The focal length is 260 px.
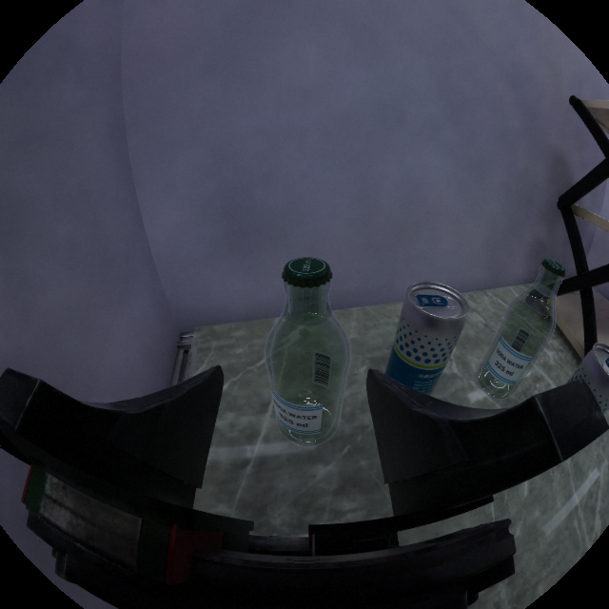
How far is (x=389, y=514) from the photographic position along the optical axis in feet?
0.513

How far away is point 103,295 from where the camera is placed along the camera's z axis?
0.178 metres

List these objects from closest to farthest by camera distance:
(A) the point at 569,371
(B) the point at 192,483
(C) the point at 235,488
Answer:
(B) the point at 192,483
(C) the point at 235,488
(A) the point at 569,371

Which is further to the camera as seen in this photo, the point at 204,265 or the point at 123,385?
the point at 204,265

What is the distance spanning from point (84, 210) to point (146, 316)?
0.143 metres

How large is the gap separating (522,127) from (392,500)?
548 mm

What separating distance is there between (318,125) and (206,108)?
0.127 m

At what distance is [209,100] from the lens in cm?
20.5

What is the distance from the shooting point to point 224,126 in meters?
0.226

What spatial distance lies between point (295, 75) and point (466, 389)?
411mm

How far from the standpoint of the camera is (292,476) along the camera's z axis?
192 mm

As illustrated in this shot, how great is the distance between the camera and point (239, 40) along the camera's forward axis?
16.8cm

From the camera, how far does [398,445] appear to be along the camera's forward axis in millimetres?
87

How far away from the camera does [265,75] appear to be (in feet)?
0.658

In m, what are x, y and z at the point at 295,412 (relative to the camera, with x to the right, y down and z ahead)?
(-0.007, 0.079, 0.178)

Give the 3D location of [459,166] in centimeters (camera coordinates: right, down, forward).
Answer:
(22.6, -20.2, 29.3)

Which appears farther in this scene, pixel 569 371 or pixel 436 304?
pixel 569 371
